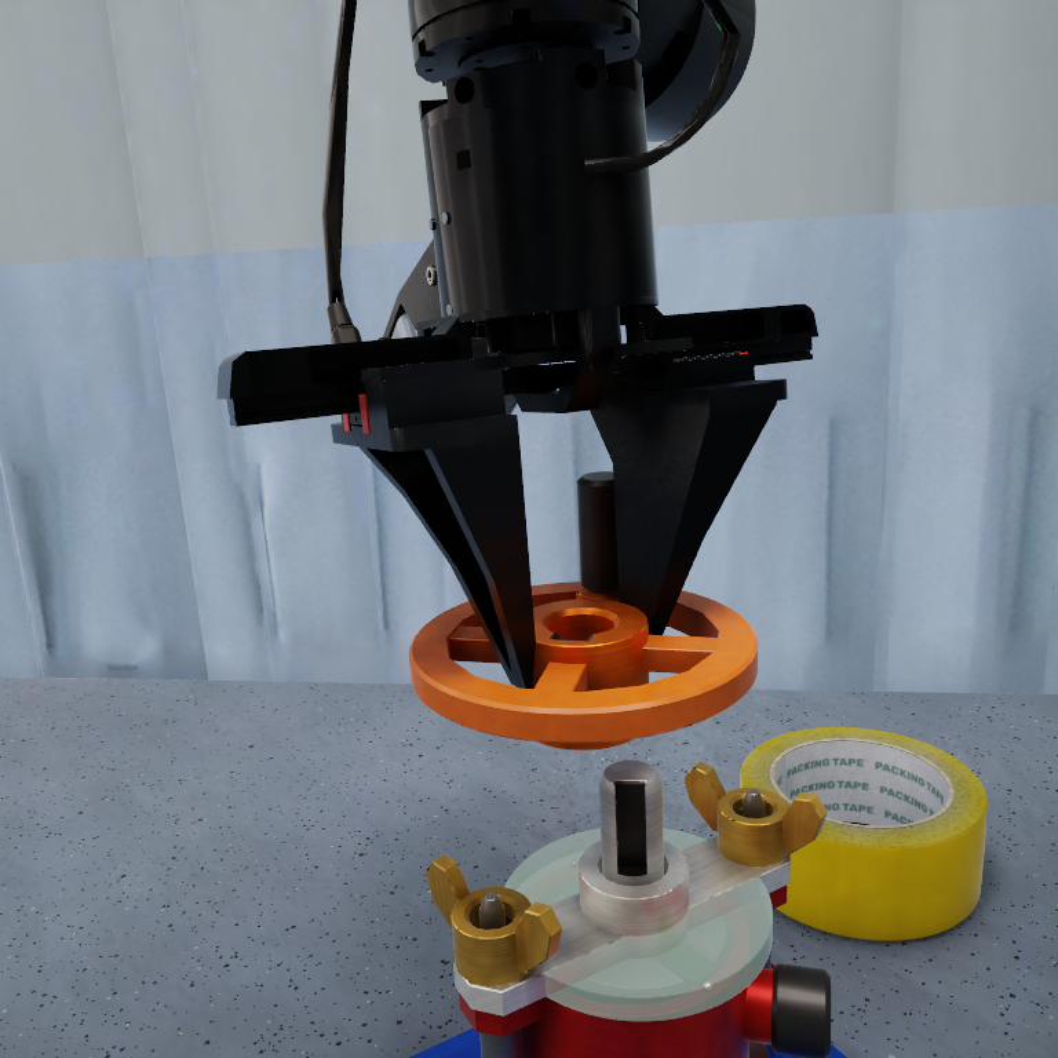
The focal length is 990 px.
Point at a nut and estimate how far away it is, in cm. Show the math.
Pixel: (537, 927)
Edges: (461, 975), (503, 887)
Apparent size = √((503 - 461)² + (975 - 887)²) = 98 px
True size ≈ 2.5 cm
Distance = focal length · true size / apparent size = 990 · 2.5 / 98 = 25.3 cm
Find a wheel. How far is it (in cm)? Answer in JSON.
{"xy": [609, 706], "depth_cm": 23.0}
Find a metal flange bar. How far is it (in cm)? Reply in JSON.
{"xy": [683, 919], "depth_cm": 28.2}
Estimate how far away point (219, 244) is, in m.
0.674
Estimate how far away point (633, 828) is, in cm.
28.0
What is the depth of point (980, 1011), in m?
0.375
